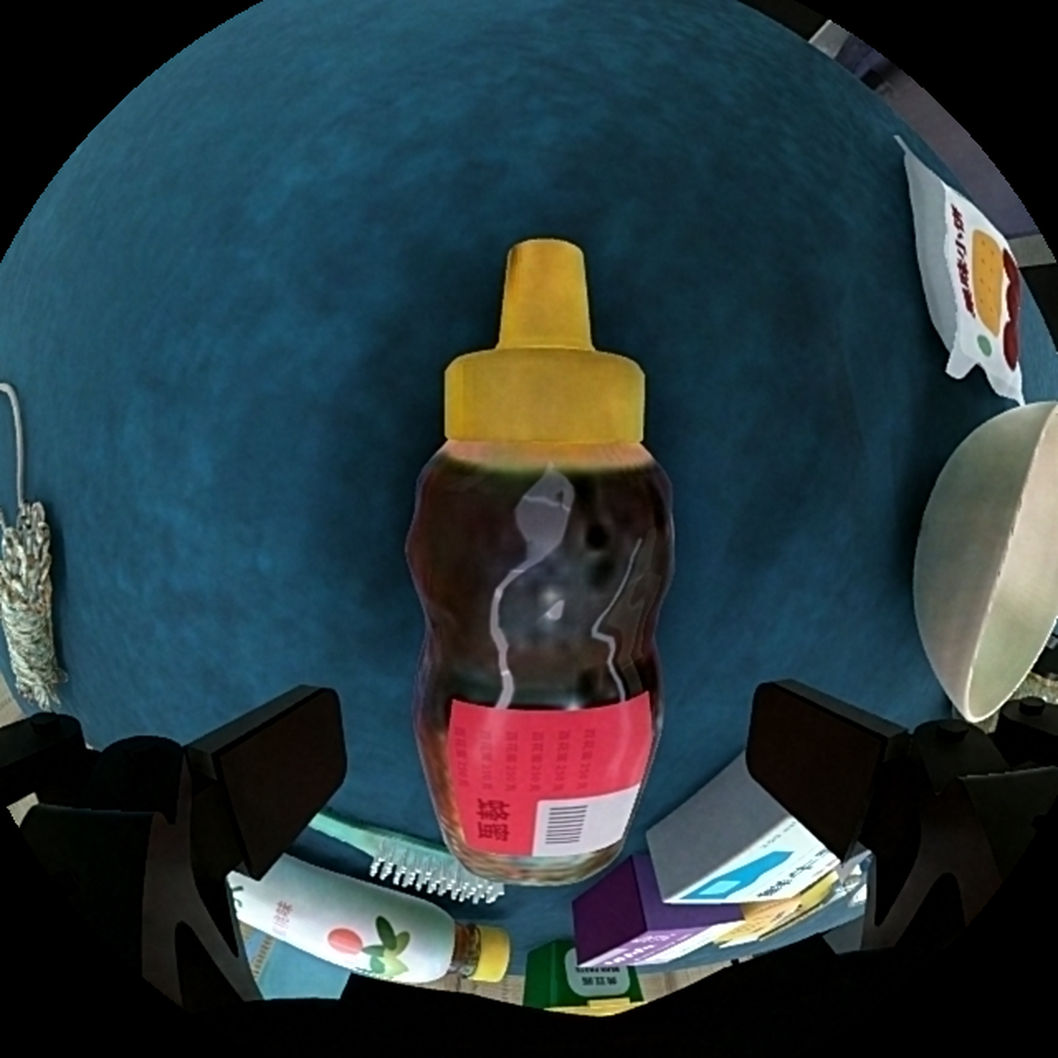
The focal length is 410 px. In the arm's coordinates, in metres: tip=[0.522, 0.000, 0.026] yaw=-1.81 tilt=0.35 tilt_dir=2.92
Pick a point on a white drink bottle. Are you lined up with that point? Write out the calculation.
White drink bottle: pixel (347, 911)
Where the gripper would land: (542, 636)
Offset right in the image ≈ -0.097 m
Offset up in the image ≈ -0.164 m
Image right, in the arm's axes = (cos(yaw), sin(yaw)) = (cos(-1.81), sin(-1.81)) = (-0.237, -0.972)
Image up, in the arm's axes = (-sin(yaw), cos(yaw)) = (0.972, -0.237)
Move = offset right * image right + offset up * image up = -0.097 * (-0.237, -0.972) + (-0.164) * (0.972, -0.237) = (-0.136, 0.133) m
Target = tip + move = (0.522, 0.000) + (-0.136, 0.133) = (0.386, 0.133) m
Distance to move = sqrt((-0.136)^2 + 0.133^2) = 0.190 m
Lined up (within 0.02 m)? 0.190 >= 0.02, so no
